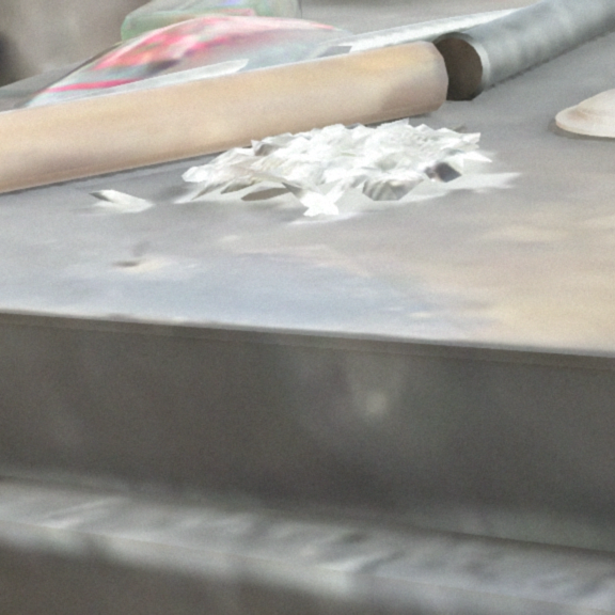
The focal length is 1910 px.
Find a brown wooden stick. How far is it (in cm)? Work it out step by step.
Location: (415, 81)
Edges: (123, 90), (136, 167)
Span in pixels = √((136 − 123)² + (167 − 90)²) = 78 px
Real span ≈ 1.1 cm
Distance = focal length × real span ÷ span in pixels = 1910 × 1.1 ÷ 78 = 26.9 cm
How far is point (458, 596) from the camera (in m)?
0.18
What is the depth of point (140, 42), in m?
0.33
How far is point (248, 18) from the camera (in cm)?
33.4
